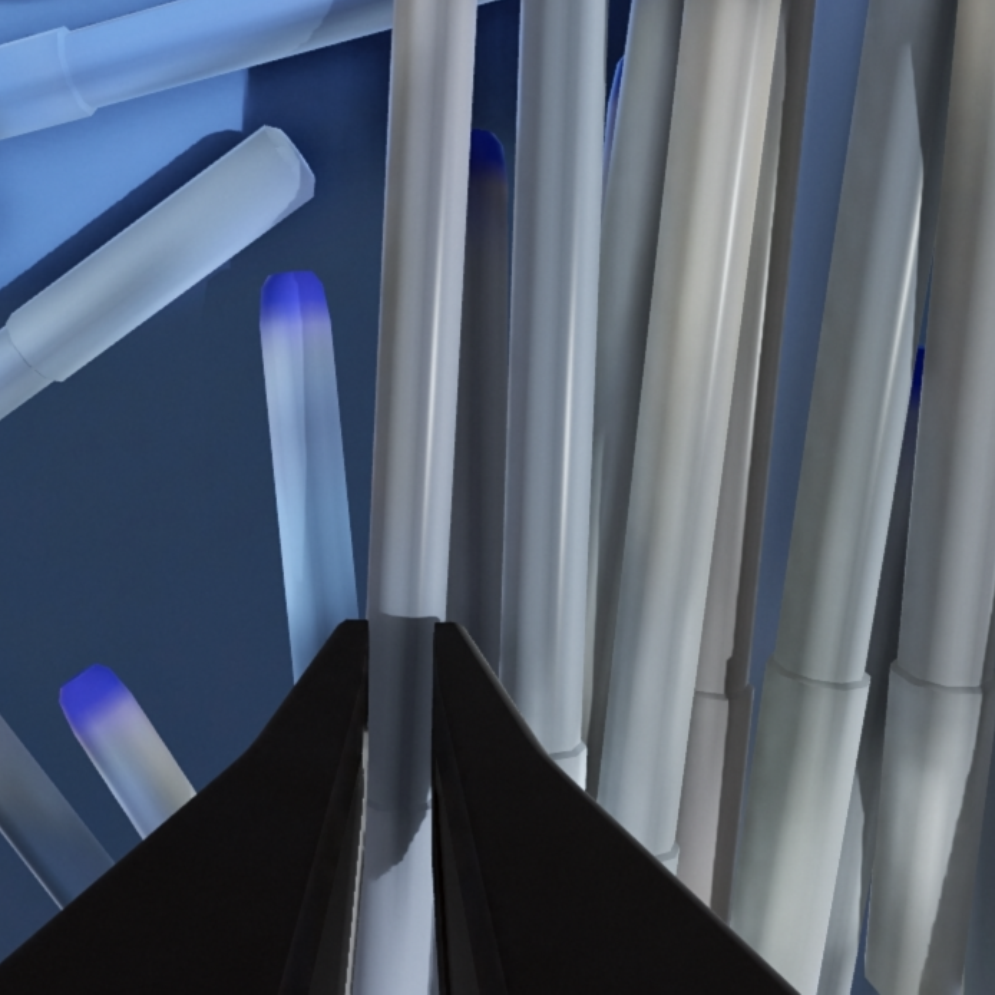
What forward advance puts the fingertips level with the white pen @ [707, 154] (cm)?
about 1.2 centimeters
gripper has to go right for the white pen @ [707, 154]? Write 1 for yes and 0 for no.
1
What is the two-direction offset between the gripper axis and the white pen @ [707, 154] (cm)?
right 2.8 centimeters, then up 5.6 centimeters
